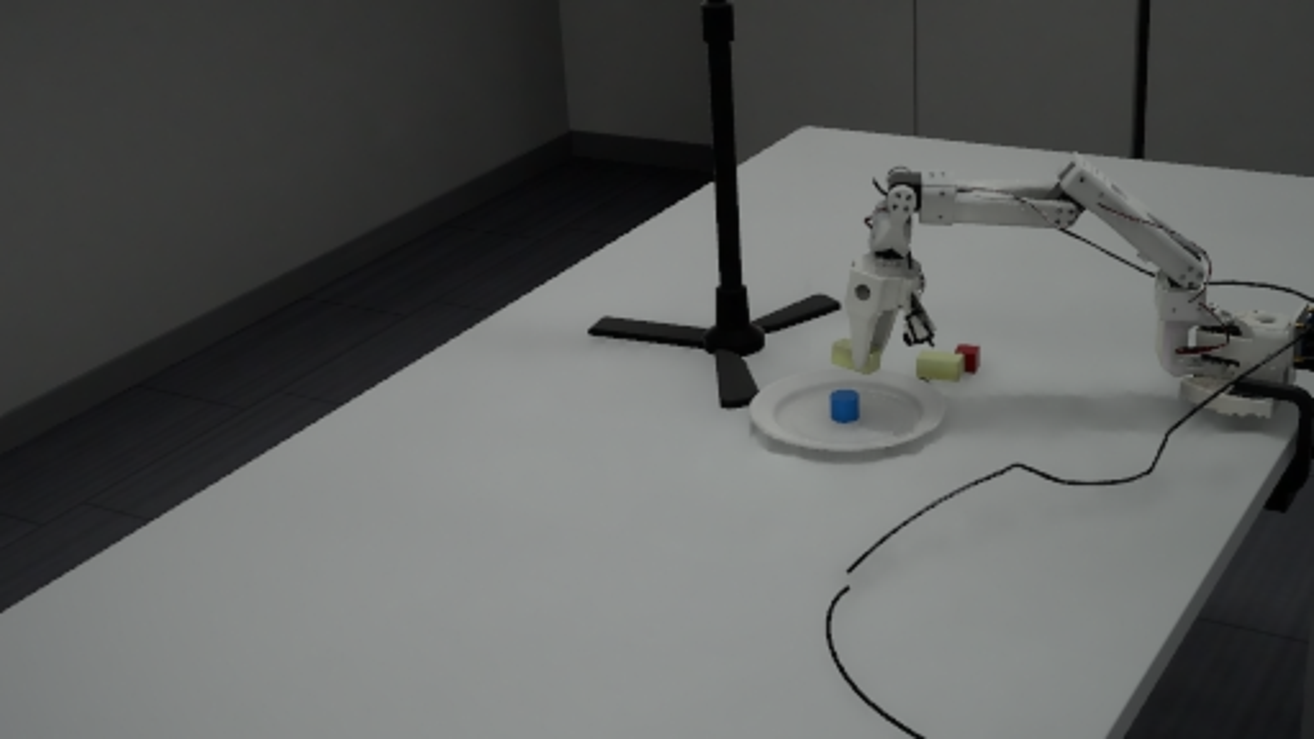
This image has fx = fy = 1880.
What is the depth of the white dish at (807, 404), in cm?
163.3
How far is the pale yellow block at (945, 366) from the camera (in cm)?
172.3
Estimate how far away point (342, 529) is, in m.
1.53
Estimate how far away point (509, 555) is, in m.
1.47
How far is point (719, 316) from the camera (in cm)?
180.4
